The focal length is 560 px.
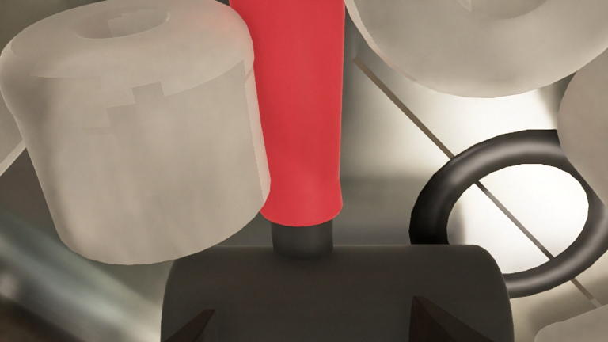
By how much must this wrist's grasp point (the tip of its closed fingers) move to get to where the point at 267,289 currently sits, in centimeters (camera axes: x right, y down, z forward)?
(-1.3, -0.3, 2.6)

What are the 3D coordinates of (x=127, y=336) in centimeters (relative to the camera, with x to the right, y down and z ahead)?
(-7.0, 6.6, 22.2)

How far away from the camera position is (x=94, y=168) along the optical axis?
117 mm

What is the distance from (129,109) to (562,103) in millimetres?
127

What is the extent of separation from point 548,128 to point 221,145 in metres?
0.11

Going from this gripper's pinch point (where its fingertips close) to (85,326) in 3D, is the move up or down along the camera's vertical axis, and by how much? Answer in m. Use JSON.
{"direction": "down", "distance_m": 0.022}

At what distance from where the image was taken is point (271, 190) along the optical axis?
0.528ft

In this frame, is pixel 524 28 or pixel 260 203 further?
pixel 260 203

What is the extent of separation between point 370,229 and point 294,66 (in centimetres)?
8.2

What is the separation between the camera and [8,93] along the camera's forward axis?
4.55 inches

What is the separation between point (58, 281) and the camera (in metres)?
0.21

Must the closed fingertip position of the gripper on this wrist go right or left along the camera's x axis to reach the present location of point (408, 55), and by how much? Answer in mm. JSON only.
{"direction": "right", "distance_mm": 18}

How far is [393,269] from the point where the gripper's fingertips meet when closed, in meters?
0.04

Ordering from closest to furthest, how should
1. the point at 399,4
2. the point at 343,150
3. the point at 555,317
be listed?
the point at 399,4 → the point at 343,150 → the point at 555,317

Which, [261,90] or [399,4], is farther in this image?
[261,90]

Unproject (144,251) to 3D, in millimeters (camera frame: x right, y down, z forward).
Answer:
(-36, 18, 128)

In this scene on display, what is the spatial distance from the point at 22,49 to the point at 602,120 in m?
0.14

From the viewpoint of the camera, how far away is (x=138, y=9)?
0.14 metres

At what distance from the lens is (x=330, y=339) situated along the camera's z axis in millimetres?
160

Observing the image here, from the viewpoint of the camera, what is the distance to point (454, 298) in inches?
6.42

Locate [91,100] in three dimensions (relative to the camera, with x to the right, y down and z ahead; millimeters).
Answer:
(-41, -14, 108)

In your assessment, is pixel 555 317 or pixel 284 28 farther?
pixel 555 317

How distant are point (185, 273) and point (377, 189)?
0.07 m

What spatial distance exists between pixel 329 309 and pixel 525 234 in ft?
0.28

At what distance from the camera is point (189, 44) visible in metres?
0.11

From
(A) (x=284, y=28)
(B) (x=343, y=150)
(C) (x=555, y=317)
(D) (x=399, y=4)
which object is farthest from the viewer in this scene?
(C) (x=555, y=317)

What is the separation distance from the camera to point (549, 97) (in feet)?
0.56
